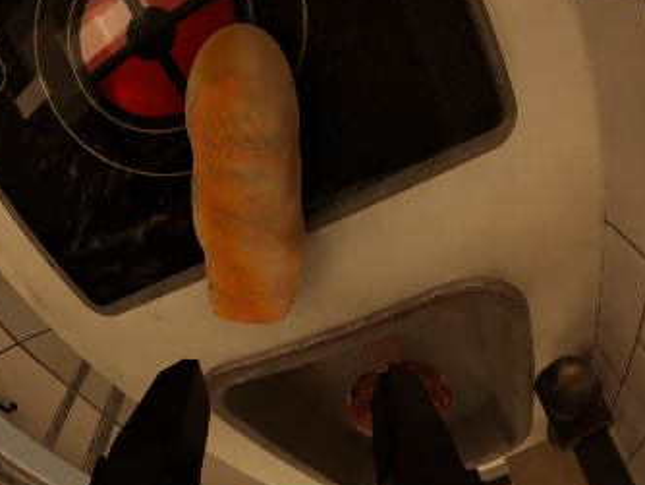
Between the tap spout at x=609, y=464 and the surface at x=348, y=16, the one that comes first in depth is the surface at x=348, y=16.
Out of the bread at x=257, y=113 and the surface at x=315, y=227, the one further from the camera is the surface at x=315, y=227.
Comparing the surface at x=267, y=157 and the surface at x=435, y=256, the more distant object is the surface at x=435, y=256.
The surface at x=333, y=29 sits 9 cm from the camera.
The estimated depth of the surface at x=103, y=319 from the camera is 15 cm.
